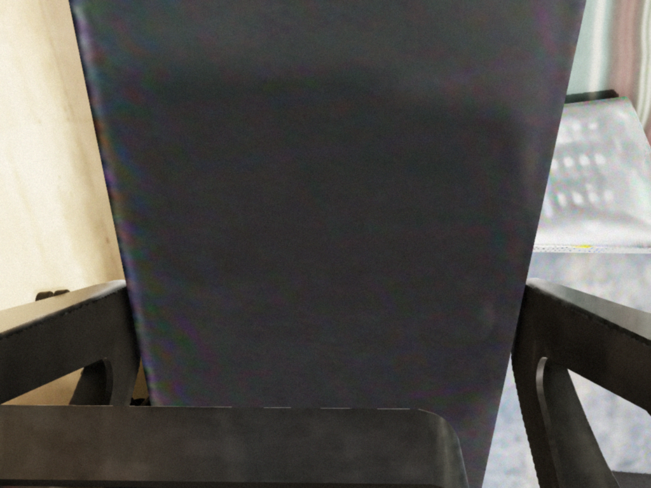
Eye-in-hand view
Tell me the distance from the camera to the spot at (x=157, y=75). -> 108 millimetres
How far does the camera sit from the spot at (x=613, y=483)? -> 113 millimetres
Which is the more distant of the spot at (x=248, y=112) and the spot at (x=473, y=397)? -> The spot at (x=473, y=397)
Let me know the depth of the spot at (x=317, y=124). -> 112 millimetres
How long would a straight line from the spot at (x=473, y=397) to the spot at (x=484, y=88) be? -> 60 millimetres
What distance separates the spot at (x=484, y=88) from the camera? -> 109 millimetres
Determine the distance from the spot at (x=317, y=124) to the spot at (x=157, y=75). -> 24 millimetres
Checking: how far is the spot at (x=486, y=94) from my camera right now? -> 109 millimetres
